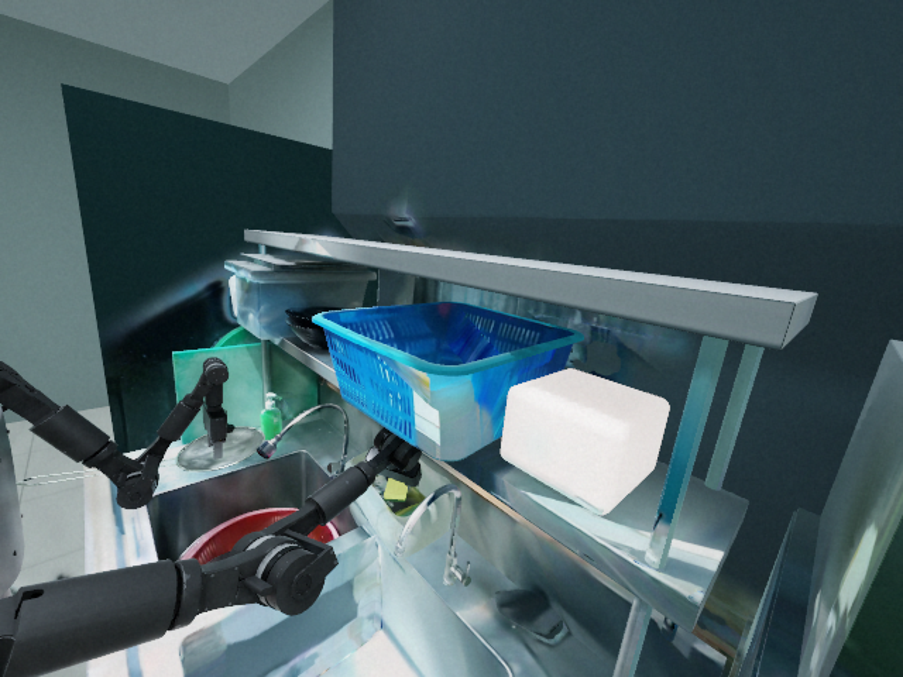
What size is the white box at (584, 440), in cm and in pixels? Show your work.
Physical size ~ 23.9 cm
Endpoints: (505, 414), (655, 464)
Size in the image = sqrt((655 - 505)**2 + (464 - 414)**2) = 158 px
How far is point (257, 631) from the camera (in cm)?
83.6
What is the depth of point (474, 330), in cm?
95.8
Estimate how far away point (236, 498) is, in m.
1.254
